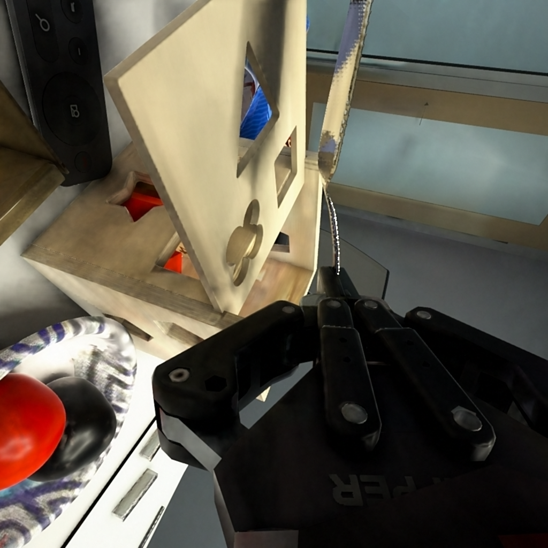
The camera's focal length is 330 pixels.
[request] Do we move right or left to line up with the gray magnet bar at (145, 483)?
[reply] left
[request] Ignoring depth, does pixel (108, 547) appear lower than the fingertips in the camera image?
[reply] yes
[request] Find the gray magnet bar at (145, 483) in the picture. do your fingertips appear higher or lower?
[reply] higher
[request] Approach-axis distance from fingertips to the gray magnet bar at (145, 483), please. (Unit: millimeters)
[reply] 103 mm
